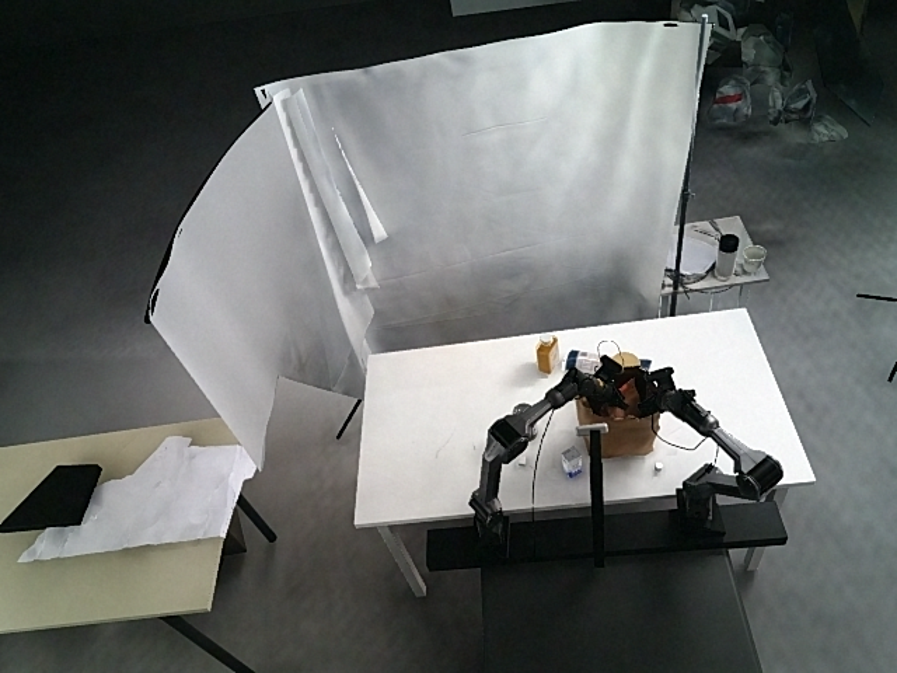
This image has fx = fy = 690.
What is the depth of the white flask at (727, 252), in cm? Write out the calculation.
True span ≈ 17.8 cm
Edge pixels: (723, 277), (730, 234)
Span in pixels = √((730 - 723)² + (277 - 234)²) = 44 px
Distance = focal length · true span / span in pixels = 690 · 17.8 / 44 = 279.1 cm
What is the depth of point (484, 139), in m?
2.367
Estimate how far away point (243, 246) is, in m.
2.094
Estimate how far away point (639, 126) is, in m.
2.309
